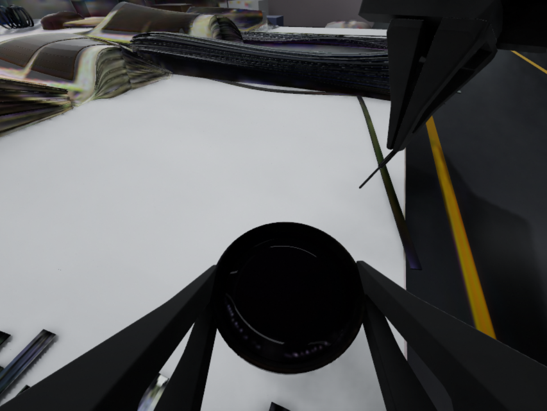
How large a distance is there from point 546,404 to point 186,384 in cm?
9.2

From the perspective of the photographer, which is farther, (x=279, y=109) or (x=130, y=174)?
(x=279, y=109)

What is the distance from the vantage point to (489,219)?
1.256m

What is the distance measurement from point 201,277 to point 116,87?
689 mm

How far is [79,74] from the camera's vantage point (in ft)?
1.964

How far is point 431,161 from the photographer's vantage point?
168.3 centimetres

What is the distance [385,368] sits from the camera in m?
0.081

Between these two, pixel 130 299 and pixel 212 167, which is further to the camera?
pixel 212 167

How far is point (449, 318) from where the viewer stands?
0.195 feet

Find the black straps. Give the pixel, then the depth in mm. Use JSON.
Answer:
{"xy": [204, 51], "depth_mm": 667}

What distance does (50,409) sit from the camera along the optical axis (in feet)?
0.135

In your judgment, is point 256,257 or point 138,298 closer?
point 256,257

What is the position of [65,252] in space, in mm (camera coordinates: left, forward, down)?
(214, 246, 48)

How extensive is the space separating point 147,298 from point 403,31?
26.7 centimetres

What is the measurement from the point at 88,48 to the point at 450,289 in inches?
58.61

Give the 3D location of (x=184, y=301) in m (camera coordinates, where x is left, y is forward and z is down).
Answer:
(0.028, 0.075, 0.031)

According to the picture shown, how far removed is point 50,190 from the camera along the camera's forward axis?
0.324 metres

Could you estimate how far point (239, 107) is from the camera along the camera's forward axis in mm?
516
